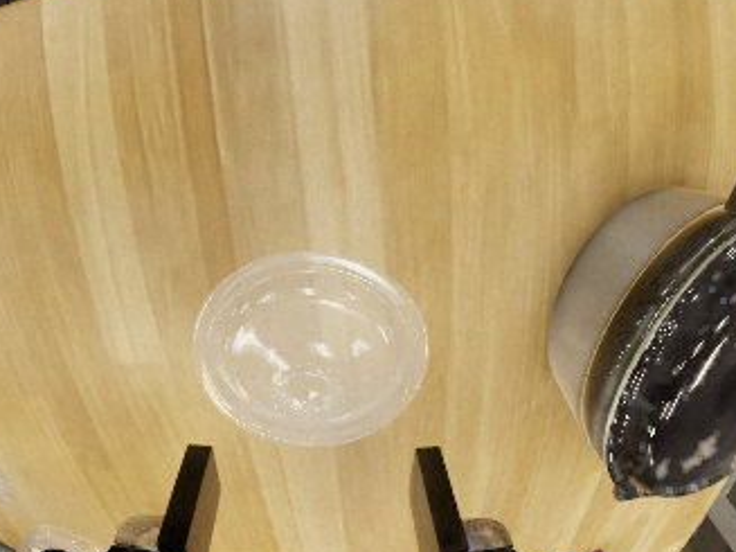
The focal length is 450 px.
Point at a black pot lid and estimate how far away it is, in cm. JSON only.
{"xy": [694, 354], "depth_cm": 10.0}
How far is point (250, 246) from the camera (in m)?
0.166
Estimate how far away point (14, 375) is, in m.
0.186
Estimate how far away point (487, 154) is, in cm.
15.7
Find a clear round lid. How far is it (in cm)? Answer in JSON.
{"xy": [255, 339], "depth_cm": 15.7}
